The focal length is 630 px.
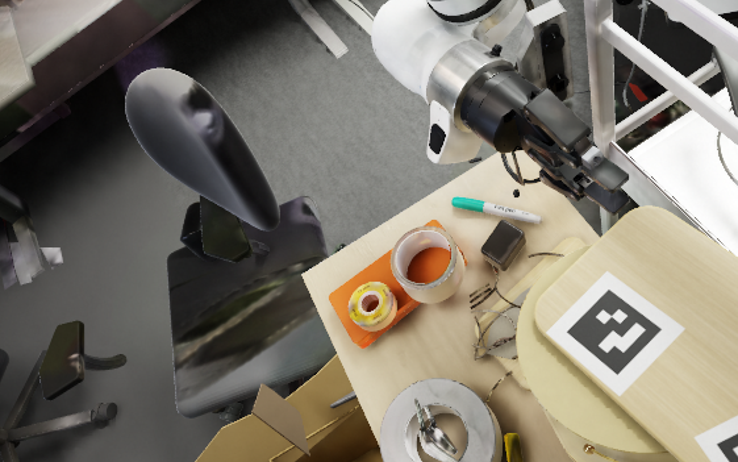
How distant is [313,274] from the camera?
0.99 m

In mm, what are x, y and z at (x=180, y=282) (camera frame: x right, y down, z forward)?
(-503, 137, 1677)

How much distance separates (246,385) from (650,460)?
1109 mm

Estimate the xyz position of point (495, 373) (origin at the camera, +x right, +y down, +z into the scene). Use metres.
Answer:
(0.164, 0.184, 0.821)

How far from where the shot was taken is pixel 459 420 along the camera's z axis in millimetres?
809

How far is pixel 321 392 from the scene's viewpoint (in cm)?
144.2

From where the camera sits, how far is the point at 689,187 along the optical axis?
2.785ft

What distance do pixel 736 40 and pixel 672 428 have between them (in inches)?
11.70

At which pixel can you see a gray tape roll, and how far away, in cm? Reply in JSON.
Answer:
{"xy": [446, 391], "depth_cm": 78.3}

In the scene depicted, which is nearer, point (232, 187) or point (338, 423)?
point (232, 187)

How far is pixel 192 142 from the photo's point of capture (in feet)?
4.13

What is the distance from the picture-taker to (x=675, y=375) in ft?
1.58

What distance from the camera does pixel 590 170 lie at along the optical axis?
56.4cm

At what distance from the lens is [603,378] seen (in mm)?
498

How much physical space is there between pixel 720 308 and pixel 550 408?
152 millimetres

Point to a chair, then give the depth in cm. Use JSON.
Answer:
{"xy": [222, 262], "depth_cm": 165.6}

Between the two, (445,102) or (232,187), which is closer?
(445,102)

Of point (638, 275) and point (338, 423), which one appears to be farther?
point (338, 423)

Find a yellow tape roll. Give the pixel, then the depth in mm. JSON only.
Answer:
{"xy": [380, 292], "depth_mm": 870}

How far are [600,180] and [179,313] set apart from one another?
130.6 centimetres
